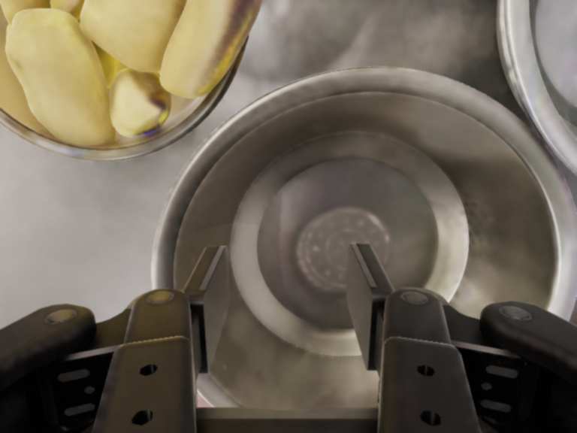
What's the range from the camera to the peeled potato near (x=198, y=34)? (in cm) 18.3 centimeters
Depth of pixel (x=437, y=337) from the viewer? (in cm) 6.9 centimeters
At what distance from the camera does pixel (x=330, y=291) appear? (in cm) 29.1 centimeters
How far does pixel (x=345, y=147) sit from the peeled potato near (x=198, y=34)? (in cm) 11.6 centimeters
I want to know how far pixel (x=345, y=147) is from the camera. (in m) 0.258 meters
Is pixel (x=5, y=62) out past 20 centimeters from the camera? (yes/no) Yes
